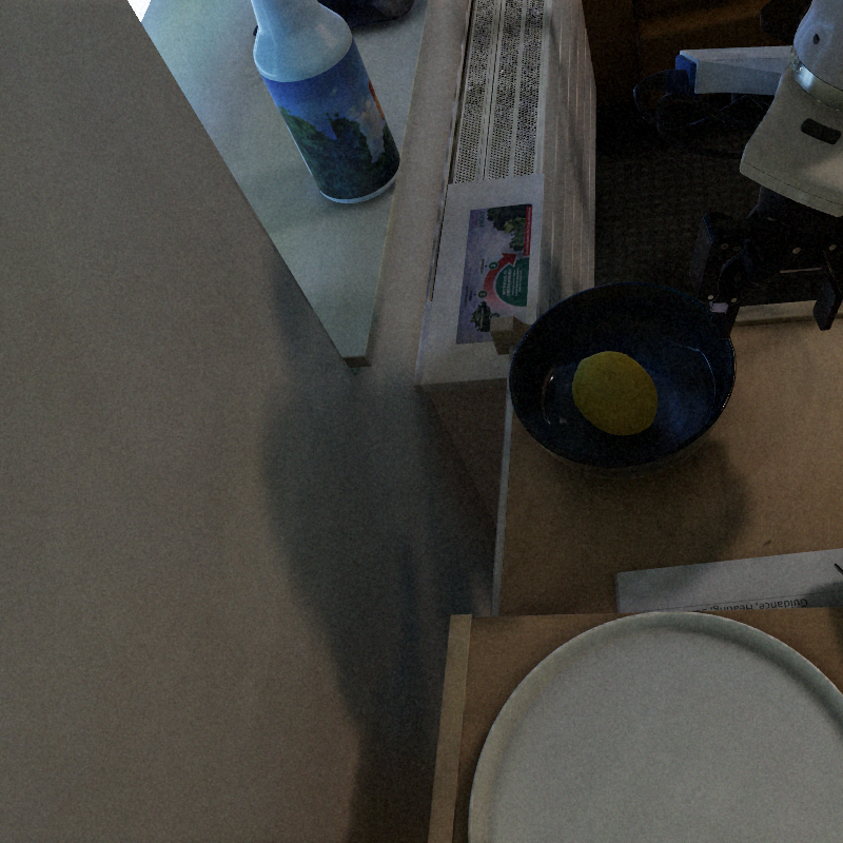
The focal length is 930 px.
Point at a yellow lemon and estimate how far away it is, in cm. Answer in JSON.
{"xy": [623, 400], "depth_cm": 74.5}
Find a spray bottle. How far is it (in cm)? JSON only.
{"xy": [292, 61], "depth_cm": 77.0}
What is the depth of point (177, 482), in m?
0.54
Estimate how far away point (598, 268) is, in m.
1.86
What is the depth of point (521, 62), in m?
1.25
